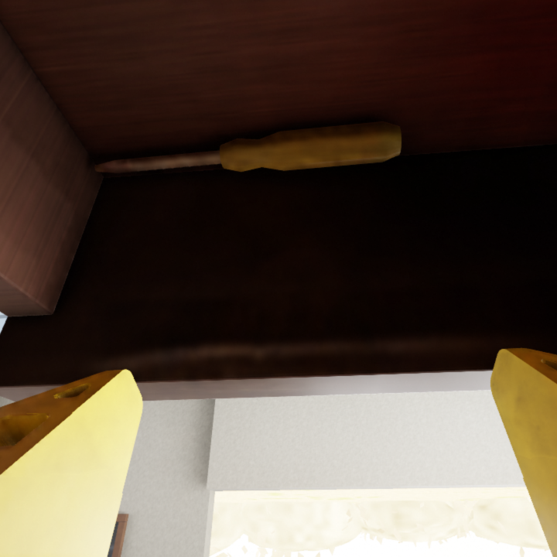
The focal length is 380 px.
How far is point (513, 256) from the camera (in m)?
0.15
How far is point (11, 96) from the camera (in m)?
0.14
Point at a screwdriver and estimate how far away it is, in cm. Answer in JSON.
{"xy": [282, 148], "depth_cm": 17.0}
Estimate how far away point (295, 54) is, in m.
0.15
